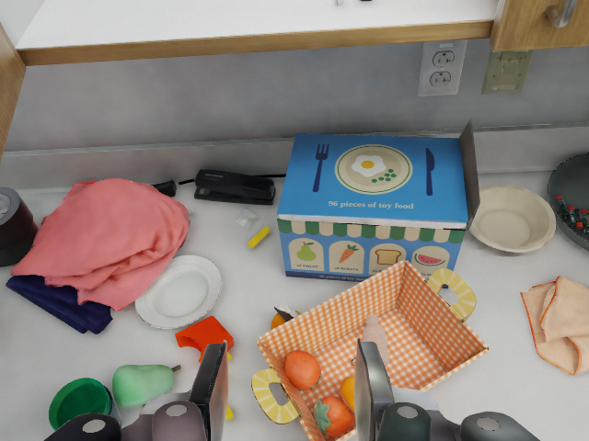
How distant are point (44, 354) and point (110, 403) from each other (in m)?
0.216

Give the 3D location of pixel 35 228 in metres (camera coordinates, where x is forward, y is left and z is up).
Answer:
(1.000, 0.508, -0.015)

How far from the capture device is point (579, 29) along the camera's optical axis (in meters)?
0.428

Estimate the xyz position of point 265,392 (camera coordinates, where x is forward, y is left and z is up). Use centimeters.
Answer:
(66.6, 3.8, -22.5)

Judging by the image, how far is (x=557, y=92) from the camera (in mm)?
902

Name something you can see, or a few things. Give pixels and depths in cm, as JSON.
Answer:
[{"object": "orange-red toy fruit", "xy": [326, 419], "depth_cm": 68.9}, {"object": "pink cloth", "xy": [106, 265], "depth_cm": 90.8}, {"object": "red toy fruit", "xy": [300, 362], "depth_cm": 73.7}, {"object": "white plate", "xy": [166, 296], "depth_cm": 90.0}, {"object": "blue toy food box", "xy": [347, 231], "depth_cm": 78.6}]

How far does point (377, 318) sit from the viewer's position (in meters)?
0.837

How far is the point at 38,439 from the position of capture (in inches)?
30.11

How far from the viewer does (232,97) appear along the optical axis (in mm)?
924

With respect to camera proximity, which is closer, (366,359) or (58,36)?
(366,359)

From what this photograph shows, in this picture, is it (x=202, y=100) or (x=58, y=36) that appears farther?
(x=202, y=100)

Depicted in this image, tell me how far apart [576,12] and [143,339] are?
0.752m

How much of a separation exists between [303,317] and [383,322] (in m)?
0.157

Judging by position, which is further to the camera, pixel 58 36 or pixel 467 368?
pixel 467 368

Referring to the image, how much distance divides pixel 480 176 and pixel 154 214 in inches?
25.23

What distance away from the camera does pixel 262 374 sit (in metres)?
0.687

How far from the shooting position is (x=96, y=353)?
2.780 feet

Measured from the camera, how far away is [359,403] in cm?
15.2
